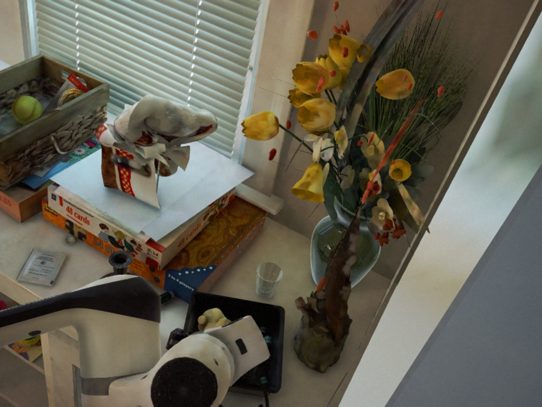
Question: point (84, 307) vs point (192, 133), which is further away
Answer: Point (192, 133).

Question: Is point (81, 310) nearer than 30 centimetres to the camera or not? Answer yes or no.
Answer: No.

Question: What's the distance from my viewpoint to the crumpled printed sheet at (145, 135) in centimeters?
Answer: ~97.5 centimetres.

